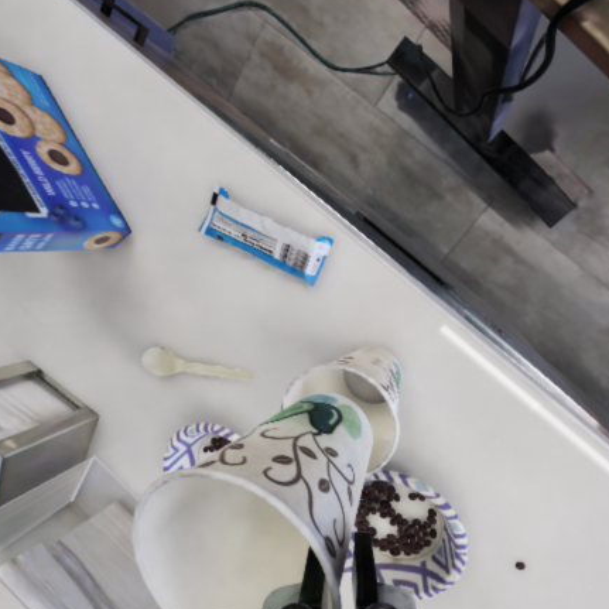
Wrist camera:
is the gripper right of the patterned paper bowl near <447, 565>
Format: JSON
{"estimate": false}

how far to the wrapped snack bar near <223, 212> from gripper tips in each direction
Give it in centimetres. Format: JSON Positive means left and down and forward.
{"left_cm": 11.8, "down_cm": -19.4, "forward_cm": 22.1}

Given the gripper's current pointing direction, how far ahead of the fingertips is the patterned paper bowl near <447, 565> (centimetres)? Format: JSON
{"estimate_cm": 18.9}

